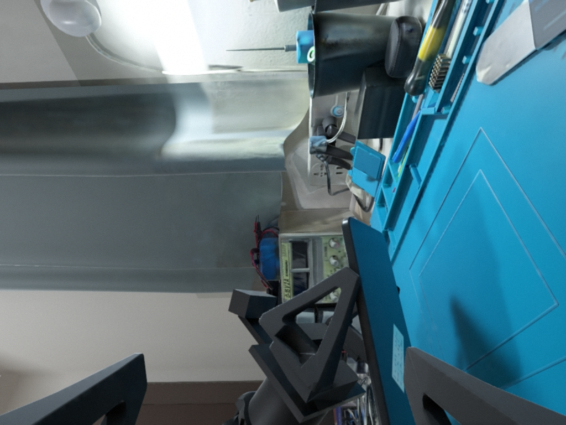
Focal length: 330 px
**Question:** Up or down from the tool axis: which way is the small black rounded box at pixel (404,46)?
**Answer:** Move up.

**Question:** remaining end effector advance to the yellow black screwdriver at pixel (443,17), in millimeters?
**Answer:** Still 194 millimeters.

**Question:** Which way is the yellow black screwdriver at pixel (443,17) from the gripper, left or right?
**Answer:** Confirmed: right.

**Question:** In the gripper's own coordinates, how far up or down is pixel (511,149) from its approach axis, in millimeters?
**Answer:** In the tool frame, the vertical correction needed to align with pixel (511,149) is 67 millimeters up.

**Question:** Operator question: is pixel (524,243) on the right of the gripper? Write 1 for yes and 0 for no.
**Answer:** 1

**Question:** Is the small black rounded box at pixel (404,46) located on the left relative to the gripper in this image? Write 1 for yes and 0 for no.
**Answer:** 0

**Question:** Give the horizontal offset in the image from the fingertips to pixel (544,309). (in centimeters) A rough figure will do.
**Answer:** Should be 15 centimeters to the right.

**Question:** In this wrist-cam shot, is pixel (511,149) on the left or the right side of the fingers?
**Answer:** Pixel (511,149)? right.

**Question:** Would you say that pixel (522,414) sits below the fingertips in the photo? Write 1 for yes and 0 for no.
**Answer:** 1.

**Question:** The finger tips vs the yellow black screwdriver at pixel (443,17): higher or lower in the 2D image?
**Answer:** The finger tips are lower in the 2D image.

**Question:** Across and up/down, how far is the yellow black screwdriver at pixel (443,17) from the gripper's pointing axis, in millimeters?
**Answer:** Go 130 millimeters to the right and 165 millimeters up.

